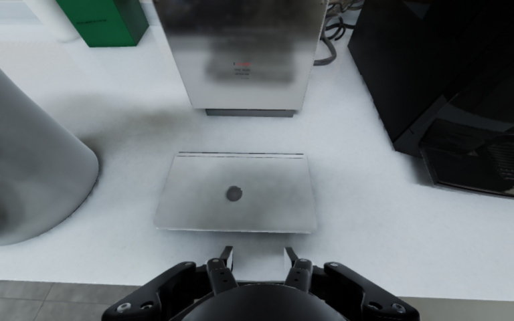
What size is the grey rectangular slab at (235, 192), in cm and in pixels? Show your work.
Physical span: about 17.4 cm
Edge pixels: (163, 192), (312, 194)
Span in pixels = sqrt((312 - 163)^2 + (194 - 192)^2) = 149 px
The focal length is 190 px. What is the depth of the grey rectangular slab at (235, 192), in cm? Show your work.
Depth = focal length * physical span / span in pixels = 190 * 17.4 / 149 = 22.2 cm
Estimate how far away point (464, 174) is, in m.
0.22
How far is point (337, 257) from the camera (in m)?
0.20
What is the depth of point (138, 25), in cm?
46.1
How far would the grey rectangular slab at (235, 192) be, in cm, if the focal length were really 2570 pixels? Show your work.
Depth = focal length * physical span / span in pixels = 2570 * 17.4 / 149 = 300.1 cm
